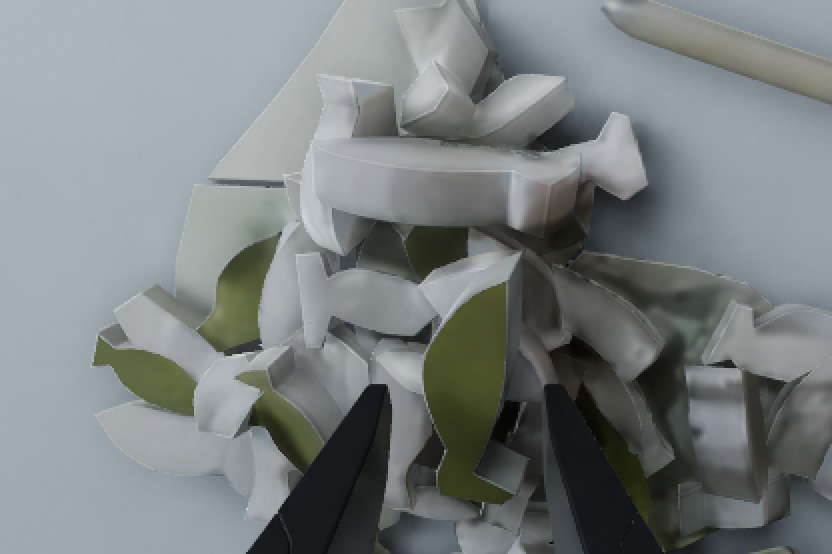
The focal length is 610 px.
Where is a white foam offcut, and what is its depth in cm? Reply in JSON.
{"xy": [401, 169], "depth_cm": 12.7}
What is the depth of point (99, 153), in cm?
18.5
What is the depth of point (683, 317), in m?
0.167
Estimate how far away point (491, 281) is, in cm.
12.2
